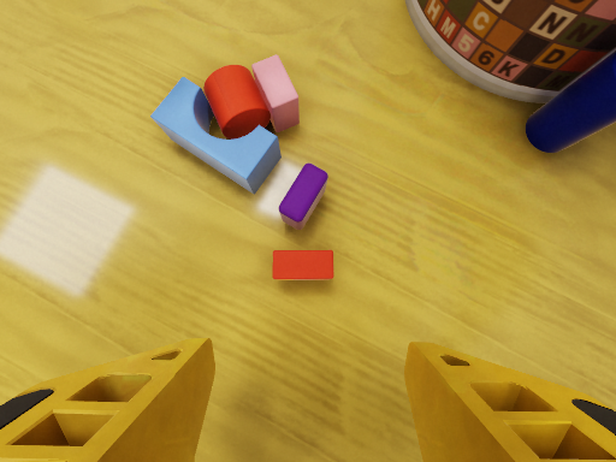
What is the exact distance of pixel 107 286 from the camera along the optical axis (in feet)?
0.59

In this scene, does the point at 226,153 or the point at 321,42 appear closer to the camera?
the point at 226,153

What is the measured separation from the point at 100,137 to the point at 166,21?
0.285ft

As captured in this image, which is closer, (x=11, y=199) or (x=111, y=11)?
(x=11, y=199)

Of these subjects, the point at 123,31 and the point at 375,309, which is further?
the point at 123,31

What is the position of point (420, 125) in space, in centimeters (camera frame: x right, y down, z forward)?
(6.9, -6.4, 19.8)

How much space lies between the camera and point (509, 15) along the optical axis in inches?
6.21

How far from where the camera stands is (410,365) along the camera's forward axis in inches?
3.44

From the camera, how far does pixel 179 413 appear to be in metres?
0.07

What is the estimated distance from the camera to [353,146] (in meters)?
0.20

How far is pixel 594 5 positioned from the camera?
0.452ft

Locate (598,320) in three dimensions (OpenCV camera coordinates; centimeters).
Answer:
(16.1, 5.0, 18.0)

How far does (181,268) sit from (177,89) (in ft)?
0.31

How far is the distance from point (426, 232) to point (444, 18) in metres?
0.12

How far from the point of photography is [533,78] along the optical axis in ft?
0.60

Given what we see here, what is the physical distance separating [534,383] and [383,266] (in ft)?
0.39

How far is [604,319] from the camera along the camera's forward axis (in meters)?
0.18
